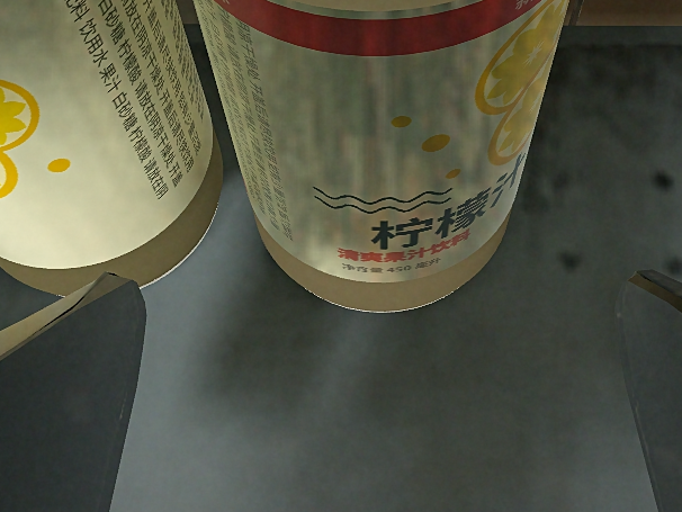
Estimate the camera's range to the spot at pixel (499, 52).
Approximately 0.124 m.

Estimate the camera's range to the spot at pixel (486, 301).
Approximately 0.209 m.

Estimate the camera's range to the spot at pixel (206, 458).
Approximately 0.195 m.

